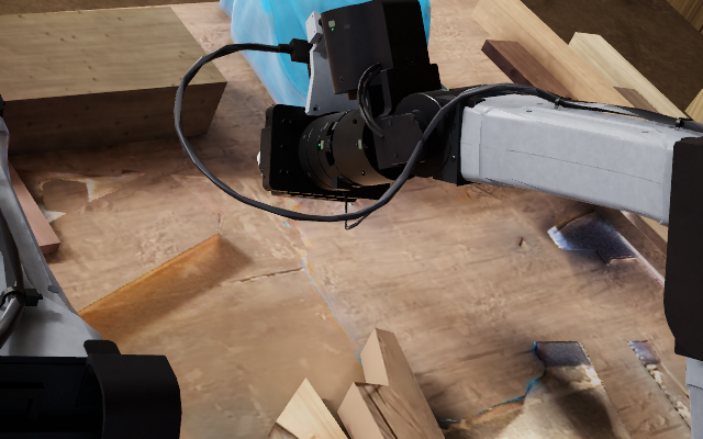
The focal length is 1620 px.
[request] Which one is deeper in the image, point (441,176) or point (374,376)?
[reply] point (374,376)
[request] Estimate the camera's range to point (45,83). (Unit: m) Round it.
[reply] 1.3m
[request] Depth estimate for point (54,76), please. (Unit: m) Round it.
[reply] 1.3m
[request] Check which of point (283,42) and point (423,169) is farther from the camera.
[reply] point (283,42)
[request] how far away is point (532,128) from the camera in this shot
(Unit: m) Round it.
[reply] 1.0m
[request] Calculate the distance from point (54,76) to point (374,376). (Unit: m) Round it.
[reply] 0.4m
